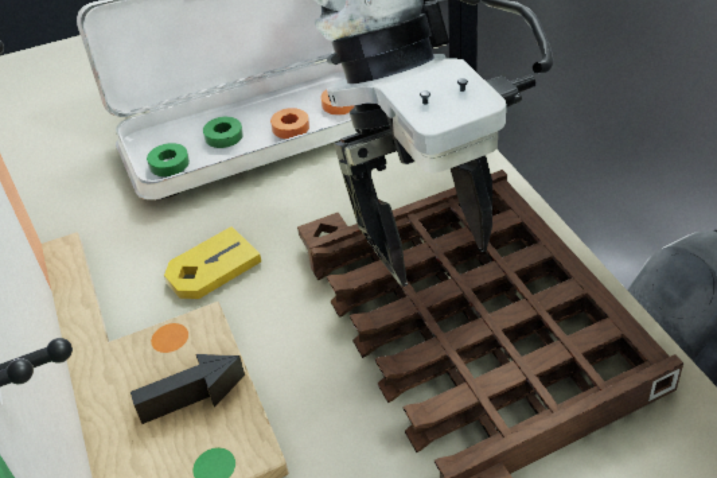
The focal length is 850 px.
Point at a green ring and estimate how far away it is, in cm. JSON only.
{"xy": [228, 136], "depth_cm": 64.7}
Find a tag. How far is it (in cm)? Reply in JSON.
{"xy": [221, 263], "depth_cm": 55.4}
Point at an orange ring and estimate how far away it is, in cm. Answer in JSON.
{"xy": [285, 129], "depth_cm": 65.2}
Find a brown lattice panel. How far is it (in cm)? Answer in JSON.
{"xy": [509, 455], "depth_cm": 42.7}
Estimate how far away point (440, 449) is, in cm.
45.3
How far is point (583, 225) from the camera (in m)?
1.67
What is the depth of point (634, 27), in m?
2.22
